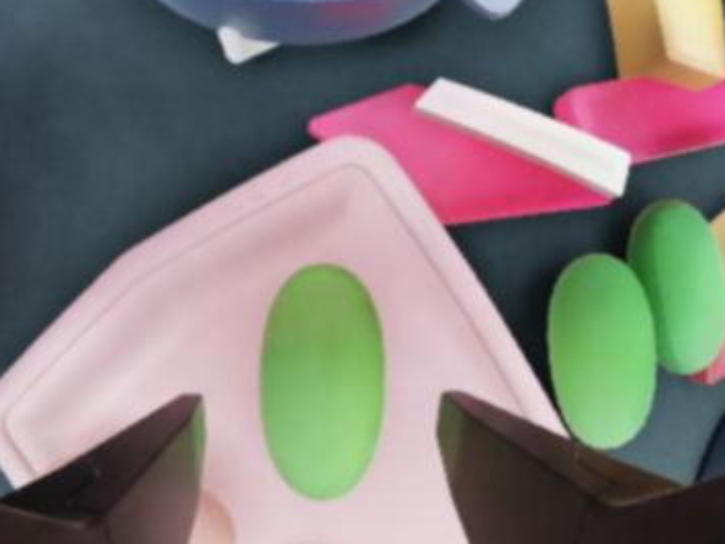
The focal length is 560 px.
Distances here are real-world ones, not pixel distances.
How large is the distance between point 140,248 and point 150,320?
21mm

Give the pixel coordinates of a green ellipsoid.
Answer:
[297,381]

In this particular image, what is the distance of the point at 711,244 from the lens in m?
0.155

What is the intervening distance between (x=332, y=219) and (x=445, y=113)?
0.150ft

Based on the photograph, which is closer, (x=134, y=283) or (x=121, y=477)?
(x=121, y=477)

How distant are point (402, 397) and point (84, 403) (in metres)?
0.093

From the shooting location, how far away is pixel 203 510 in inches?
4.95

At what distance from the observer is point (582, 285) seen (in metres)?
0.152

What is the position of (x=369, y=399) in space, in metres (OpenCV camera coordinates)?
(0.002, 0.031, 0.133)

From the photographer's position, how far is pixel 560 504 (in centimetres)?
6.6

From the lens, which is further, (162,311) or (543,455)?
(162,311)

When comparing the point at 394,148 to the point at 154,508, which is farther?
the point at 394,148

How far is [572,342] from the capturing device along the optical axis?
151 mm

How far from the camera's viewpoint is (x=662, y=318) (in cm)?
15.6

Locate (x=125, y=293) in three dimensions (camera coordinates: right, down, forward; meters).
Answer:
(-0.066, 0.005, 0.146)

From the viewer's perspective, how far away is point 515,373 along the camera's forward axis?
158 millimetres

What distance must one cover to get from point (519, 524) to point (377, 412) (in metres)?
0.064

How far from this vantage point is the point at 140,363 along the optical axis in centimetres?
14.6
